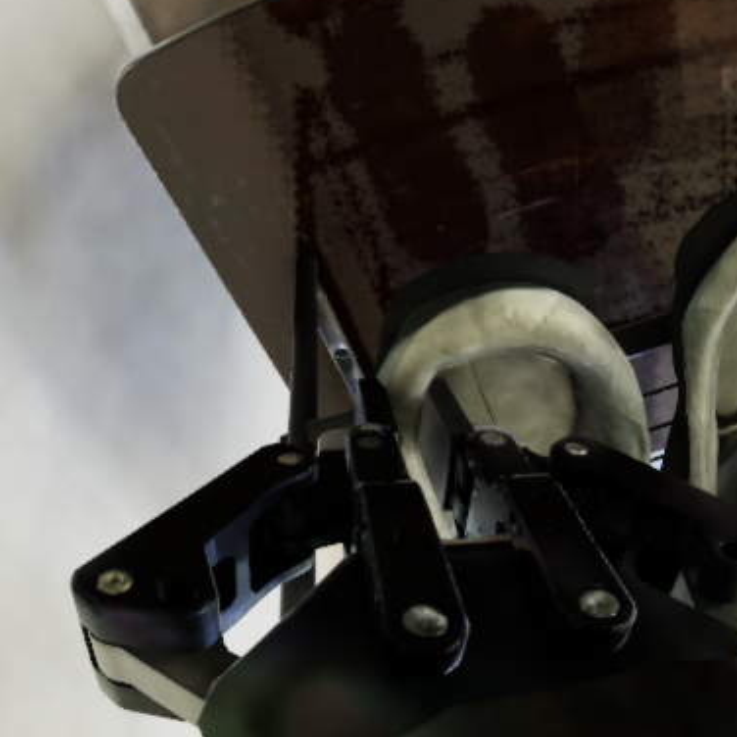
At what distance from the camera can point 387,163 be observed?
333 millimetres

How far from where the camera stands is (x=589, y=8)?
27.4 centimetres

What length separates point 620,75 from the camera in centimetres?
30.1

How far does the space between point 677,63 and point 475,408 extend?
270 mm

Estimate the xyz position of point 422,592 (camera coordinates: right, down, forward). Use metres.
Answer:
(0.008, 0.031, 0.079)

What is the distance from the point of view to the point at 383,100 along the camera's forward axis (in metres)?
0.31

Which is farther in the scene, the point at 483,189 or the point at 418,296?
the point at 483,189

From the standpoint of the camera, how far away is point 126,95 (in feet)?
0.94

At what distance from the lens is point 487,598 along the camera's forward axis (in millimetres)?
86

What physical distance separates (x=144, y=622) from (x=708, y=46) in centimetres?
39.2

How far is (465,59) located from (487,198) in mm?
89

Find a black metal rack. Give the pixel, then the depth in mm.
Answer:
(302, 377), 291 mm

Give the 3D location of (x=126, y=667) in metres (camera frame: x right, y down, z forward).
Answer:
(-0.036, 0.047, 0.080)

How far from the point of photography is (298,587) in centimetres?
21.2

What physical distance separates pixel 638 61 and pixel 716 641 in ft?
1.07

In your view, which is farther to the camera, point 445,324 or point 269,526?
point 445,324

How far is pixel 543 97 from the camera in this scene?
0.31 metres
